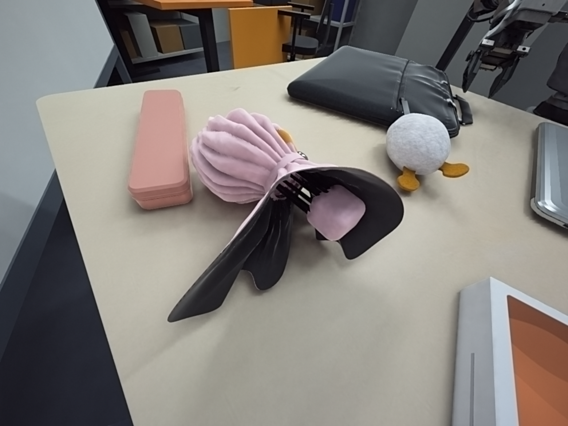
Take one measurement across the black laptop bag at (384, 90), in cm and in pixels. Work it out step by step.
True size ≈ 33.9 cm
Edge pixels: (307, 71), (471, 111)
Apparent size = √((471 - 307)² + (111 - 71)²) = 169 px
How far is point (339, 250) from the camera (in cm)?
17.6
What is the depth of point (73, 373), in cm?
65.8
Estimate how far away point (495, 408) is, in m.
0.096
